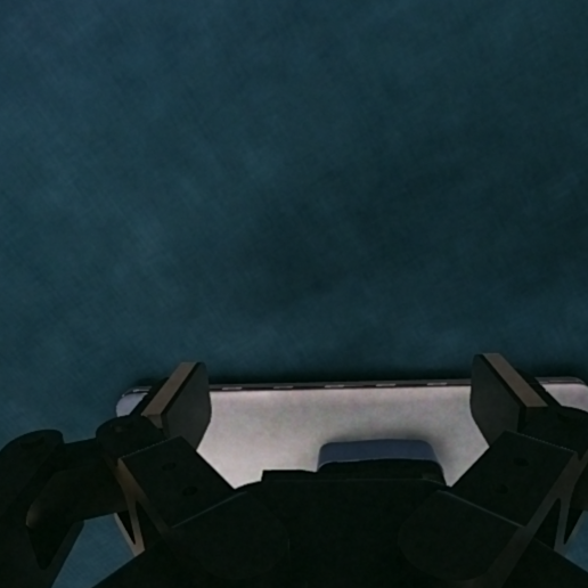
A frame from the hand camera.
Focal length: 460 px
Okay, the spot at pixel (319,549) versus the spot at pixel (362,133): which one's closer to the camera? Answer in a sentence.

Comparing how far the spot at pixel (319,549) and the spot at pixel (362,133) are from the camera, the nearer is the spot at pixel (319,549).

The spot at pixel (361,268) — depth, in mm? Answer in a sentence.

The camera is separated from the spot at pixel (361,268) by 192 mm.

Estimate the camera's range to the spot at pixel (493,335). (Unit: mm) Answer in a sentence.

Along the camera's viewing axis, the spot at pixel (493,335) is 197 mm out.

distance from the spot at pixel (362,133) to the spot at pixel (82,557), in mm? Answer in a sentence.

In the real scene, the spot at pixel (362,133) and the spot at pixel (82,557) are separated by 268 mm, point to point.

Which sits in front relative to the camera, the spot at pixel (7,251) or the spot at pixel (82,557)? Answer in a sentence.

Looking at the spot at pixel (7,251) and the spot at pixel (82,557), the camera sits closer to the spot at pixel (7,251).

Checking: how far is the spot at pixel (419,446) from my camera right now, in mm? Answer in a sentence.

The estimated depth of the spot at pixel (419,446) from the camera is 192 mm.

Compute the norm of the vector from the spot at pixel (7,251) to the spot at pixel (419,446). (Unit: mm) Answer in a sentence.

Going straight from the spot at pixel (7,251) to the spot at pixel (419,446) covers 196 mm.

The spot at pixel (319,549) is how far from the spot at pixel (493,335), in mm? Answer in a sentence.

A string stretched from the spot at pixel (493,335) to the spot at pixel (319,549) would measure 156 mm.

